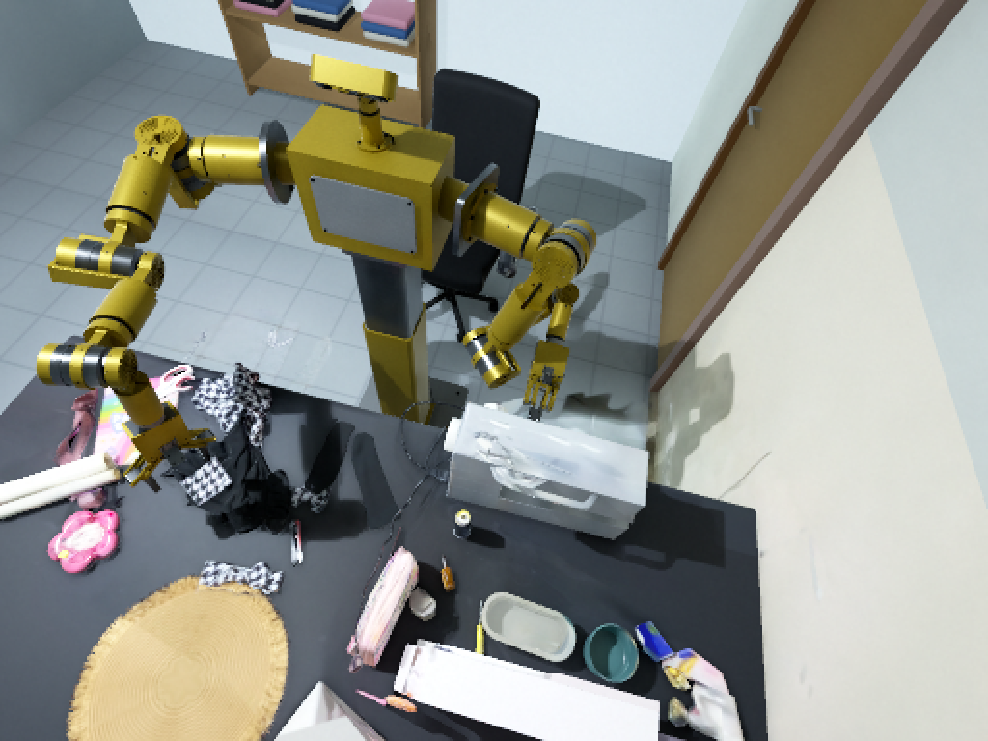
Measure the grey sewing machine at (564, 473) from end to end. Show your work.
Real span ≈ 41.2 cm
Edges: (446, 443), (646, 495)
Span in pixels = √((646 − 446)² + (495 − 443)²) = 207 px
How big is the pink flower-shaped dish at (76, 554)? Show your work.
Real span ≈ 12.6 cm
Edges: (83, 511), (83, 570)
Span in pixels = 570 − 511 = 59 px
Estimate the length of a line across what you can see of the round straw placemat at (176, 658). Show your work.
Real span ≈ 38.9 cm
Edges: (87, 658), (291, 658)
Span in pixels = 291 − 87 = 204 px
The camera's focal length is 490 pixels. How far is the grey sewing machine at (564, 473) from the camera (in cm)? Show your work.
Depth = focal length × real span ÷ span in pixels = 490 × 41.2 ÷ 207 = 97.5 cm
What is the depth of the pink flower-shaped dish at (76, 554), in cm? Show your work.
Depth = focal length × real span ÷ span in pixels = 490 × 12.6 ÷ 59 = 104.6 cm
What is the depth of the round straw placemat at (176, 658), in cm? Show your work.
Depth = focal length × real span ÷ span in pixels = 490 × 38.9 ÷ 204 = 93.4 cm
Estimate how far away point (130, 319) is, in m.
0.799
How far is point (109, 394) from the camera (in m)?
1.233
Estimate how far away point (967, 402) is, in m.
0.757
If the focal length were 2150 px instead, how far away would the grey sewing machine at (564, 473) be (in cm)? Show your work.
Depth = focal length × real span ÷ span in pixels = 2150 × 41.2 ÷ 207 = 427.9 cm
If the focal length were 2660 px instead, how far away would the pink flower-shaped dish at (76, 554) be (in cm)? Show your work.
Depth = focal length × real span ÷ span in pixels = 2660 × 12.6 ÷ 59 = 568.1 cm
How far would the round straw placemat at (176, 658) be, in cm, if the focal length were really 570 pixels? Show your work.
Depth = focal length × real span ÷ span in pixels = 570 × 38.9 ÷ 204 = 108.7 cm
